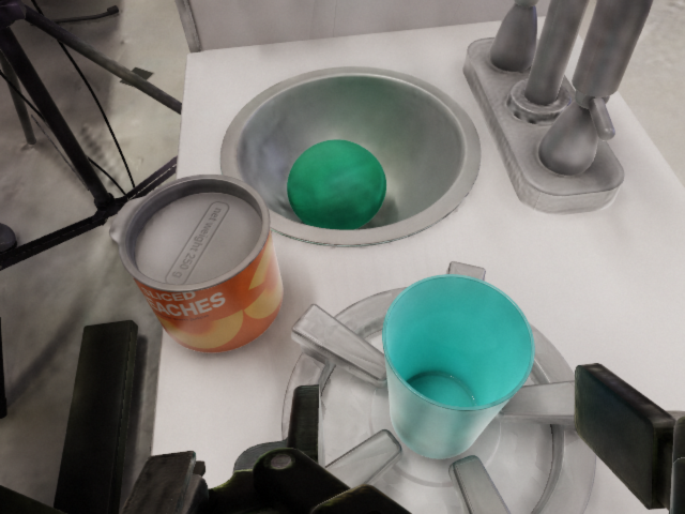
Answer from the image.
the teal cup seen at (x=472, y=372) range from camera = 22.2 centimetres
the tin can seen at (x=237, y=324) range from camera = 24.5 centimetres
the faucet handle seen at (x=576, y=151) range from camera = 29.0 centimetres
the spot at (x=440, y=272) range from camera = 28.5 centimetres
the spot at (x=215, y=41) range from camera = 41.1 centimetres
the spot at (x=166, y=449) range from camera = 23.4 centimetres
